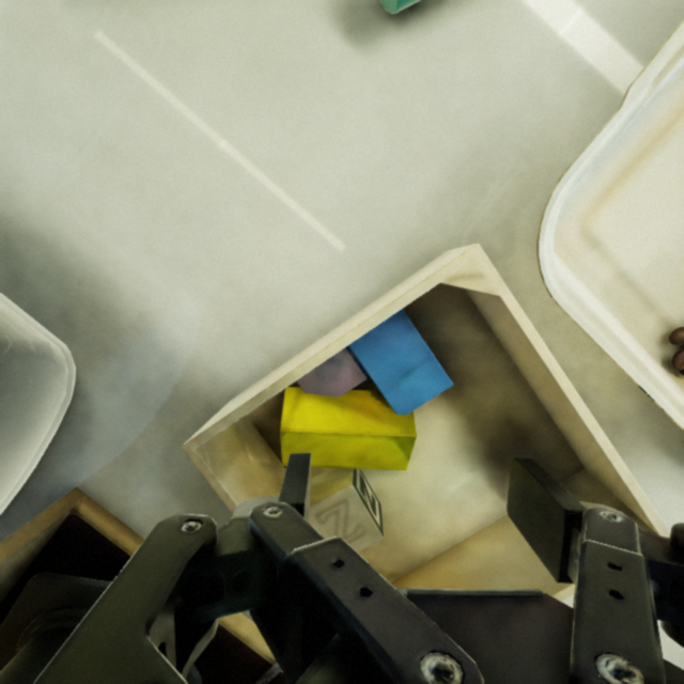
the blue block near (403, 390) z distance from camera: 20.4 centimetres
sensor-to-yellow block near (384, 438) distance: 19.9 centimetres
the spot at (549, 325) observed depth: 21.9 centimetres
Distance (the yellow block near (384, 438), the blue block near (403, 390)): 2.3 centimetres
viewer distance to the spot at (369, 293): 22.1 centimetres
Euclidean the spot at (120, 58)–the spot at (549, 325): 23.8 centimetres
